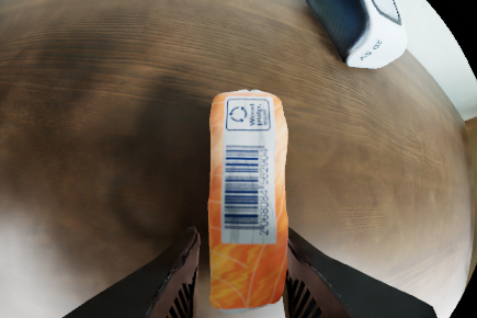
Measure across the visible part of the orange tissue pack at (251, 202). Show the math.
Real size ~ 2.4 cm
Edge pixels: (208, 202), (285, 202)
Size in the image = 285 - 208 = 77 px
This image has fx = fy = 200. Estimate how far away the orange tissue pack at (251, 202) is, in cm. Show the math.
Depth = focal length * real size / size in the image = 200 * 2.4 / 77 = 6.2 cm
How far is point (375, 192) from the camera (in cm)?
14.6
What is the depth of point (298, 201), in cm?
12.1
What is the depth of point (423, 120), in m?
0.218
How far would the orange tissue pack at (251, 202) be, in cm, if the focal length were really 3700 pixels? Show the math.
Depth = focal length * real size / size in the image = 3700 * 2.4 / 77 = 115.3 cm
